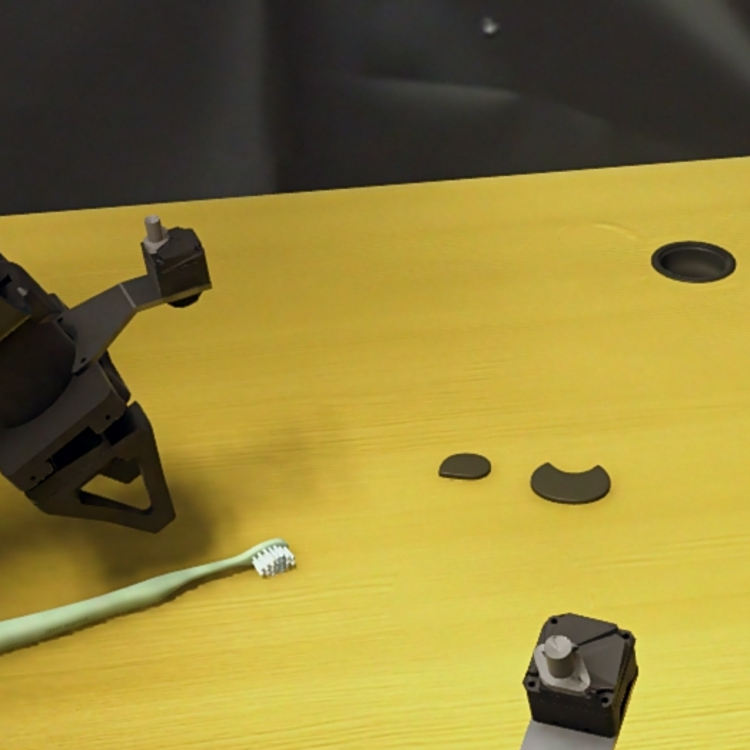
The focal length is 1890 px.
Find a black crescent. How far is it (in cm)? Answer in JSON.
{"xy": [568, 487], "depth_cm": 105.0}
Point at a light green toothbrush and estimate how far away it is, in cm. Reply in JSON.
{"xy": [276, 557], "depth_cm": 98.2}
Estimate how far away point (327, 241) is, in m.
1.289
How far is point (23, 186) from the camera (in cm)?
173.0
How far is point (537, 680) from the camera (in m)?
0.519
